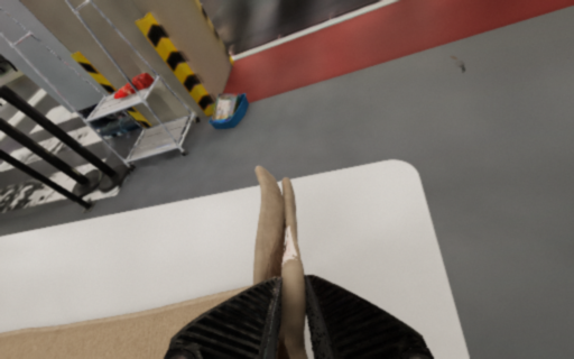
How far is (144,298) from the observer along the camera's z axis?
0.443m

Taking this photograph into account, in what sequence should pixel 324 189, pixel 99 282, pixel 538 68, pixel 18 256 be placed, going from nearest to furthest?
pixel 324 189 < pixel 99 282 < pixel 18 256 < pixel 538 68

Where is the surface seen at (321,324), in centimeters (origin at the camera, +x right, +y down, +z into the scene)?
(1.0, 4.4, 8.7)

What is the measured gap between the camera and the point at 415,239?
1.116 ft

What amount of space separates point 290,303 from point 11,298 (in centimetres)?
74.2

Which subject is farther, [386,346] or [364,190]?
[364,190]

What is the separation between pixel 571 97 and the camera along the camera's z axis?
48.79 inches

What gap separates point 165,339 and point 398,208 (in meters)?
0.345

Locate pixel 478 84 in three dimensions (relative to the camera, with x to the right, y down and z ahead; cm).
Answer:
(98.6, -48.8, 147.9)

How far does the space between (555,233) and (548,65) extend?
91.9 cm

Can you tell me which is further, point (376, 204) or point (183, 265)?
point (183, 265)

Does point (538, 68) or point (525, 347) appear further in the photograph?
point (538, 68)

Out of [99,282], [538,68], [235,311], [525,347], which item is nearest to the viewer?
[235,311]

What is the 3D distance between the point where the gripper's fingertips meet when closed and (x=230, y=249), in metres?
0.330

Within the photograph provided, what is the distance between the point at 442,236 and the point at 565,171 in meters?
0.509

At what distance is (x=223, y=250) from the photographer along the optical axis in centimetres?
44.0

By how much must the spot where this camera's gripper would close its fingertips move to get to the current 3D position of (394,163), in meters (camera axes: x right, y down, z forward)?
(0.152, -0.070, 0.292)

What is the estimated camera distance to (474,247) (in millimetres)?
1029

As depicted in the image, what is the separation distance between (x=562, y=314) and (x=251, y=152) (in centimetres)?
156.4

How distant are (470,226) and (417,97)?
815mm

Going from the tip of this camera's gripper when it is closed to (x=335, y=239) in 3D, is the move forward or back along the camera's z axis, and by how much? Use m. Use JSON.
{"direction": "forward", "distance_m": 0.255}

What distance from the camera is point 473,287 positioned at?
95.7 centimetres

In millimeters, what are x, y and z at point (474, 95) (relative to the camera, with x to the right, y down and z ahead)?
(945, -420, 1444)

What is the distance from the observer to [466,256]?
102.1cm

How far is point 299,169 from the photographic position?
5.243 feet

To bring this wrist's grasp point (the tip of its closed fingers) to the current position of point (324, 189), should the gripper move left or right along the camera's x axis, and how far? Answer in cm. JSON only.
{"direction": "right", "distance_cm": 5.4}

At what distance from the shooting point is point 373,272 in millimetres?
336
